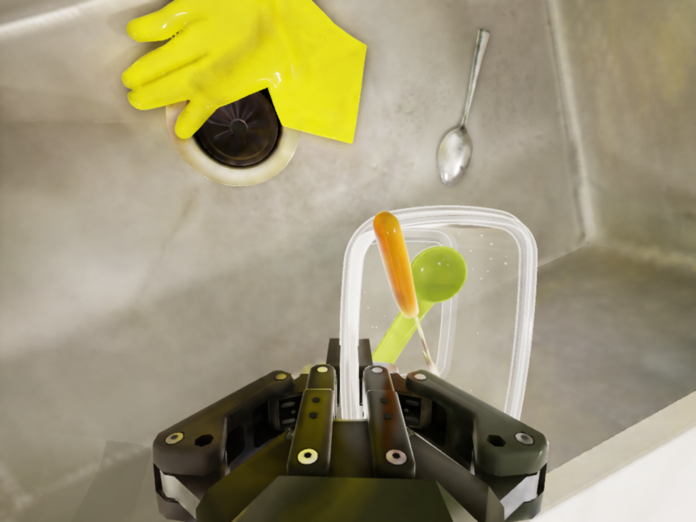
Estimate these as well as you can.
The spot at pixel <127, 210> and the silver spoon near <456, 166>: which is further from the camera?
the silver spoon near <456, 166>
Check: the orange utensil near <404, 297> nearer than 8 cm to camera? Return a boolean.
false
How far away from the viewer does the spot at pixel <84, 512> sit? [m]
0.324 m
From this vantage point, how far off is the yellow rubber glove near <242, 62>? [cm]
32.1 cm
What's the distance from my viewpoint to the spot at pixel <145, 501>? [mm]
311 mm
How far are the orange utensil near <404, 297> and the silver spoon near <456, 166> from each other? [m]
0.244 m
